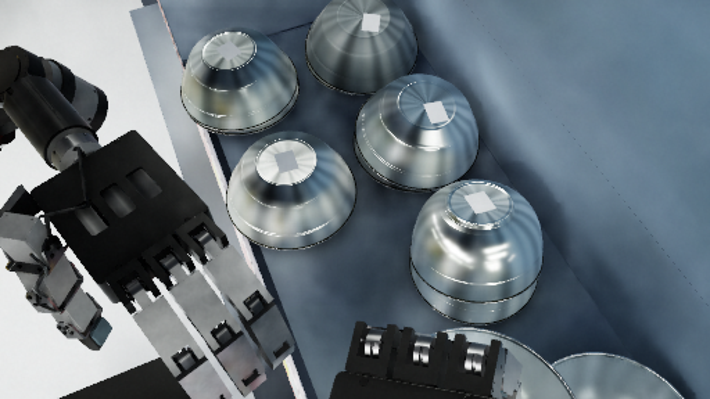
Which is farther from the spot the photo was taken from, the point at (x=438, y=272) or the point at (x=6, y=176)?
the point at (x=6, y=176)

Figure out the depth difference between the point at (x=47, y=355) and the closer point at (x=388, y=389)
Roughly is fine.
4 ft

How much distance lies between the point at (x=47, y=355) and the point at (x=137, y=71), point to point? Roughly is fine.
3 ft

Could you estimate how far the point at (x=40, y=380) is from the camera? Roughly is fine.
5 ft

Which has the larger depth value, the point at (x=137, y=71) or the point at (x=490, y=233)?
the point at (x=137, y=71)

